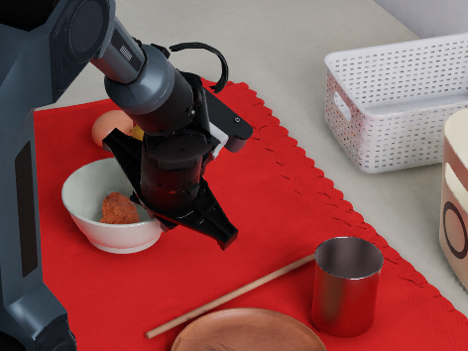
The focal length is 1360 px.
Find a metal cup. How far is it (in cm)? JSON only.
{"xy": [348, 310], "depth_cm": 131.4}
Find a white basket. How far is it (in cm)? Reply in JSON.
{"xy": [360, 133], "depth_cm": 154.8}
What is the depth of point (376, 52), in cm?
163.9
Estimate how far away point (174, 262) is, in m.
1.445
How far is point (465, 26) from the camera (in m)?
1.722
